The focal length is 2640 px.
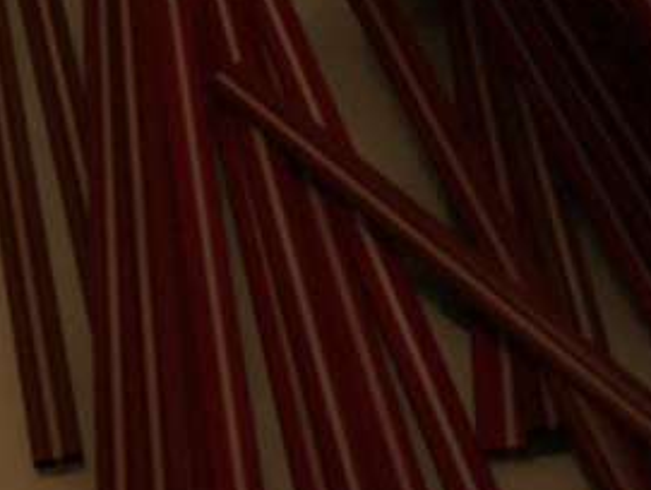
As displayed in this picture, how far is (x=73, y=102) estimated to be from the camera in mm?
360

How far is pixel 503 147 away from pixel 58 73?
6.5 centimetres

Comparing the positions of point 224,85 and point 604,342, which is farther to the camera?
point 224,85

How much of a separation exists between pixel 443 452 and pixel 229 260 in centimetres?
4.4

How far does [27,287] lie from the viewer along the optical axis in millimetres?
334

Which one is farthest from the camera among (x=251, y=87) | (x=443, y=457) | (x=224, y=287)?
(x=251, y=87)

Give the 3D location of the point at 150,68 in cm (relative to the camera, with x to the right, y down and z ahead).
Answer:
(-2.4, -2.4, 36.0)

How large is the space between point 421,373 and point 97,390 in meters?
0.039

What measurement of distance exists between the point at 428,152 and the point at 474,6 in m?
0.030

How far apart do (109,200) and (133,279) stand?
16 mm

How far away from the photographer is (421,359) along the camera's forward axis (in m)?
0.318

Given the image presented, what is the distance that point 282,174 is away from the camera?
1.124ft

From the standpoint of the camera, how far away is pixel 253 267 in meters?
0.333

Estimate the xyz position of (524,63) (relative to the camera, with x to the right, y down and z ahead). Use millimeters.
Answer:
(26, -24, 350)

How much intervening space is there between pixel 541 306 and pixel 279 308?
0.108ft

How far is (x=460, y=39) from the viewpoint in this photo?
35.8cm

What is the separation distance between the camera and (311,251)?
1.088 feet

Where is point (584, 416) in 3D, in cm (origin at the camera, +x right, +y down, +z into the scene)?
(3.0, 2.0, 30.5)

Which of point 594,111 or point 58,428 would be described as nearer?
point 58,428

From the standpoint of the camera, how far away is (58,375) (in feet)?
1.056

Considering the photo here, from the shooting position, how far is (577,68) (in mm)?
346

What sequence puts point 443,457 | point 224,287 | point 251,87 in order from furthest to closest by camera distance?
point 251,87 > point 224,287 > point 443,457
